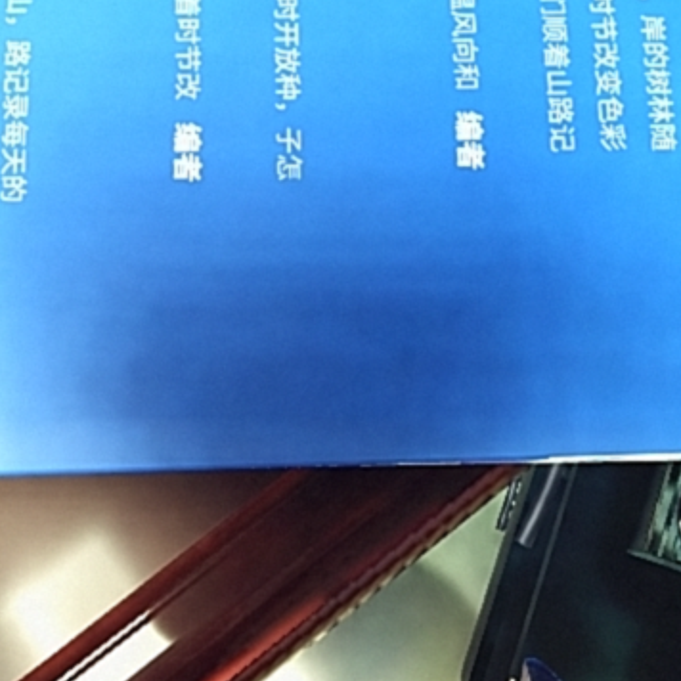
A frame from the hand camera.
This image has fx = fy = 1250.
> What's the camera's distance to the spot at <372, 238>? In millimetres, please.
That's 146 mm.
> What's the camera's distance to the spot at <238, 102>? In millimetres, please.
That's 148 mm.
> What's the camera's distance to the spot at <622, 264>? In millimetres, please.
That's 147 mm.
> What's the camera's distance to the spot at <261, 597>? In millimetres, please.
That's 157 mm.
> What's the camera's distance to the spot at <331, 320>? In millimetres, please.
That's 145 mm.
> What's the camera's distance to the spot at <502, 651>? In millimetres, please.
That's 808 mm.
